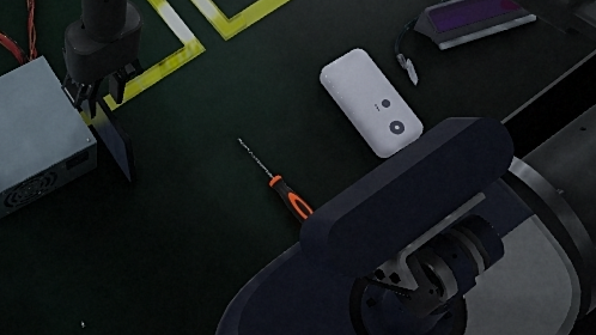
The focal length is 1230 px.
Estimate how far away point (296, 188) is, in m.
1.642
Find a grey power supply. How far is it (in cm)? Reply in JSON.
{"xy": [7, 116], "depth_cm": 154.9}
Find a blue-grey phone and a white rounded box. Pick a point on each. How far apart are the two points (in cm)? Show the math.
Blue-grey phone: at (119, 144), depth ≈ 156.7 cm
White rounded box: at (384, 117), depth ≈ 166.8 cm
Difference in the image plane ≈ 35.4 cm
Depth difference = 166.8 - 156.7 = 10.1 cm
Total distance = √(difference in the image plane² + depth difference²) = √(35.4² + 10.1²) = 36.8 cm
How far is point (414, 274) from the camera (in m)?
0.806
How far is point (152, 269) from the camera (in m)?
1.577
